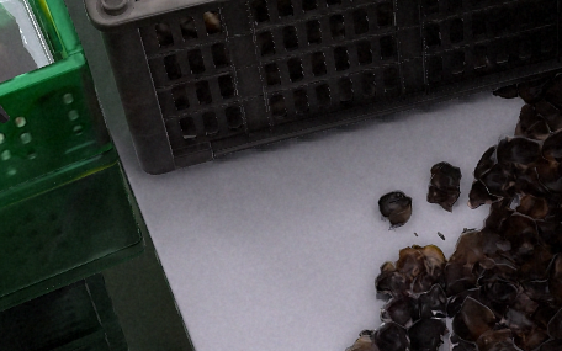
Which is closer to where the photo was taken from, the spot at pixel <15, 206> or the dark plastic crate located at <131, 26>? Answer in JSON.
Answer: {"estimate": "dark plastic crate located at <131, 26>"}
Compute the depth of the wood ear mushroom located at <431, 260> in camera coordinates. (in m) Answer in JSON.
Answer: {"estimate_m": 2.37}
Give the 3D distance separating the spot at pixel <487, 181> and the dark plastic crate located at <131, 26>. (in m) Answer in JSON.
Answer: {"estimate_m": 0.40}
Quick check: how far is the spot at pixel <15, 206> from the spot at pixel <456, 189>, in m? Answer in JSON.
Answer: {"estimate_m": 0.45}
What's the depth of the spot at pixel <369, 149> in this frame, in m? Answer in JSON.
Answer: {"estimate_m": 2.44}
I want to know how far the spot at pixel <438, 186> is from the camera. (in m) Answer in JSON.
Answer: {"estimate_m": 2.40}
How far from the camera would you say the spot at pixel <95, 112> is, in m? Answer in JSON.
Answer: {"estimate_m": 2.43}
